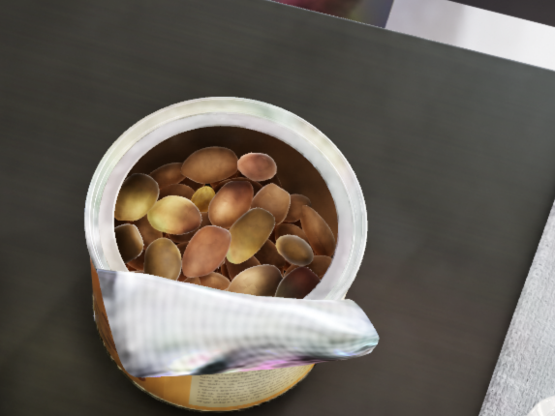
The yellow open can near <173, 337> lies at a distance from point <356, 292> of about 0.11 meters.
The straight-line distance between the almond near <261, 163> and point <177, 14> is 0.11 meters.
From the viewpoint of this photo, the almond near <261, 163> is 0.38 meters away.
